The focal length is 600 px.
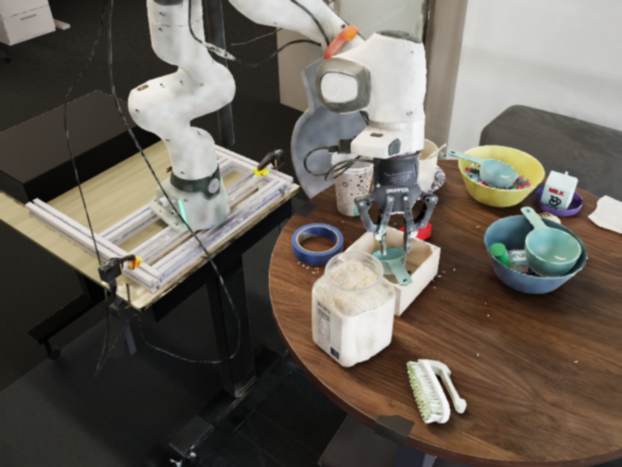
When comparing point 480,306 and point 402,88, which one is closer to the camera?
point 402,88

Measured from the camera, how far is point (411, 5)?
2.484 m

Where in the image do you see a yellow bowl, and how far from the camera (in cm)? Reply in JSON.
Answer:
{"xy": [481, 194], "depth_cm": 122.5}

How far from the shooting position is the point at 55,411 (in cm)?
207.7

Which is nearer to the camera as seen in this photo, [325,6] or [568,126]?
[325,6]

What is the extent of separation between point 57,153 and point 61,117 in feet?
0.730

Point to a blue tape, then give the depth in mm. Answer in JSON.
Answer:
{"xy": [316, 258], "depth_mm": 1098}

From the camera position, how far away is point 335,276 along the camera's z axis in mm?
912

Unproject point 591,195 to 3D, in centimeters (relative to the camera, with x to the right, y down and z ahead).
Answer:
(60.3, -8.1, 127.8)

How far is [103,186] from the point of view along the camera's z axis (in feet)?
5.724

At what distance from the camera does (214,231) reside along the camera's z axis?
1519 millimetres

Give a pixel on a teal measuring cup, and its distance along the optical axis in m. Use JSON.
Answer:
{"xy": [548, 249], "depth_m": 1.088}

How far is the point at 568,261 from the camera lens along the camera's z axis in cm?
105.9

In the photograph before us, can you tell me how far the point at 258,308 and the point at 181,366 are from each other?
398 millimetres

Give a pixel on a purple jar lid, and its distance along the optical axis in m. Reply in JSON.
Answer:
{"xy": [577, 201], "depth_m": 1.259}

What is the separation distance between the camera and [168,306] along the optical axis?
145.5cm

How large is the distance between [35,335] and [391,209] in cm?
165.7

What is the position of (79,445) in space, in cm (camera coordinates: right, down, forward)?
(-76.6, 70.2, 197.1)

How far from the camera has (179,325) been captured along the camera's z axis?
238.1cm

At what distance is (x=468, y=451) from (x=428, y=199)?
1.299 feet

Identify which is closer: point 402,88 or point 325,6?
point 402,88
